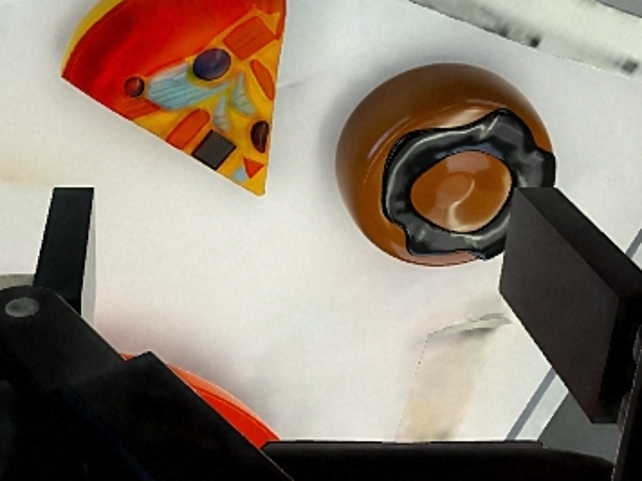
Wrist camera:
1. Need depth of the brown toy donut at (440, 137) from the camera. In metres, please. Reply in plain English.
It's about 0.256 m away.
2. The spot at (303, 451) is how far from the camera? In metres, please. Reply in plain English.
It's about 0.100 m away.
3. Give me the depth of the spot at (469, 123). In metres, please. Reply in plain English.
It's about 0.256 m away.
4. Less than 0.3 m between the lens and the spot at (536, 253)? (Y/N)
Y
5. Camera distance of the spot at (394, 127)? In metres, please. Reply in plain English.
The camera is 0.256 m from the spot at (394, 127).
